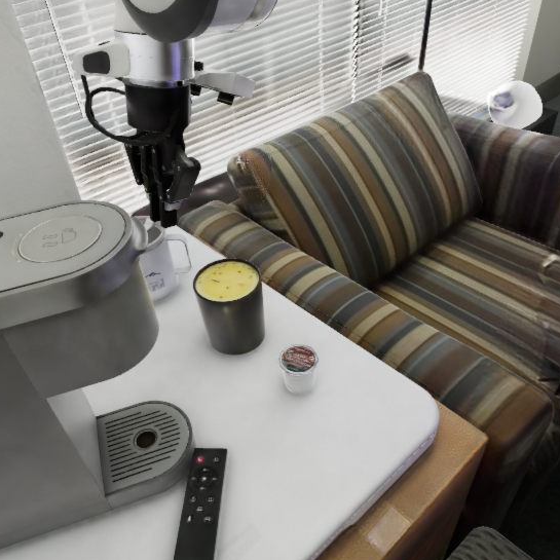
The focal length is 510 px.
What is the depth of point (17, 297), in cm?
34.8
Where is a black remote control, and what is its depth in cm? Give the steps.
Position in the image: (203, 514)
Edge pixels: (181, 516), (220, 521)
Size in the image = sqrt((220 - 181)^2 + (521 - 516)^2) = 39 px
Physical size ≈ 4.1 cm
Distance = focal length * physical size / size in the image = 510 * 4.1 / 39 = 53.6 cm
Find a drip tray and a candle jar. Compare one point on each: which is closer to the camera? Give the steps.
Drip tray: pixel (141, 465), depth ≈ 54.8 cm
Candle jar: pixel (243, 312), depth ≈ 64.4 cm
Depths: 54.8 < 64.4
Answer: drip tray
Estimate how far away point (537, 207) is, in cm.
119.7
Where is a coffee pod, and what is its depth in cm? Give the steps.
Position in the image: (302, 367)
Edge pixels: (297, 343), (297, 393)
Size in the image = 393 - 343 = 50 px
Physical size ≈ 6.2 cm
Distance = focal length * physical size / size in the image = 510 * 6.2 / 50 = 63.2 cm
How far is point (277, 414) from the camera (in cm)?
61.8
